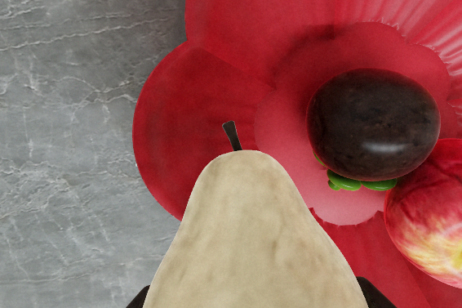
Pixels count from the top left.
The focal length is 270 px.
Before grasping the dark purple mangosteen, should you move the gripper right? (yes/no) Yes
Up or down from the gripper's aim in the wrist cam: how far to the dark purple mangosteen? In cm, please. Up by 5 centimetres
Along the approach direction, how far must the gripper still advance to reach the dark purple mangosteen? In cm, please. Around 5 centimetres
